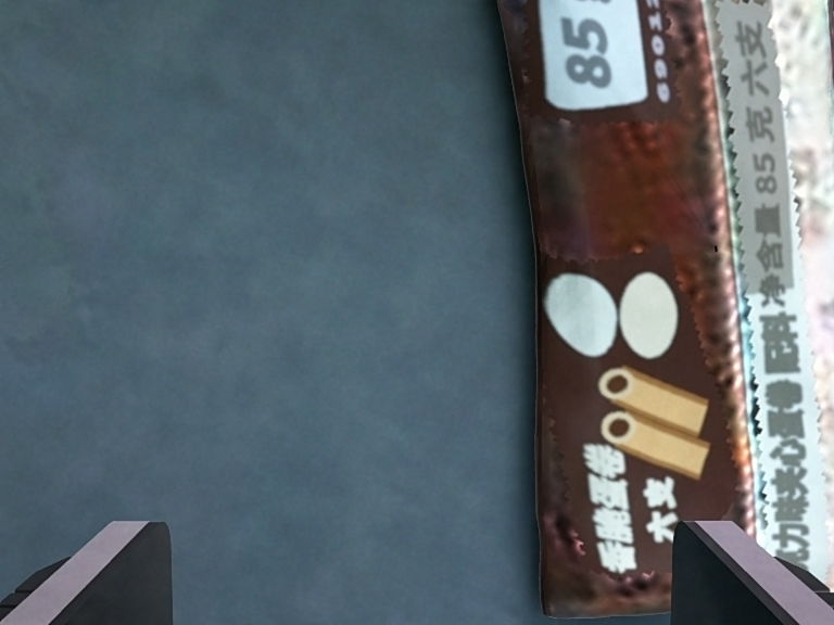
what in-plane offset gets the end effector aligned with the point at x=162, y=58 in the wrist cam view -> Left by 74mm, up by 101mm
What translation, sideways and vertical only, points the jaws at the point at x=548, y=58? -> Right by 34mm, up by 97mm
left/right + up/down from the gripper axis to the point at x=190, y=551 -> Left by 69mm, down by 45mm
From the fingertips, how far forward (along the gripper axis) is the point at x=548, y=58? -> 112mm
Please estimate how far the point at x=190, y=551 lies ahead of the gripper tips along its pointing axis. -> 129mm
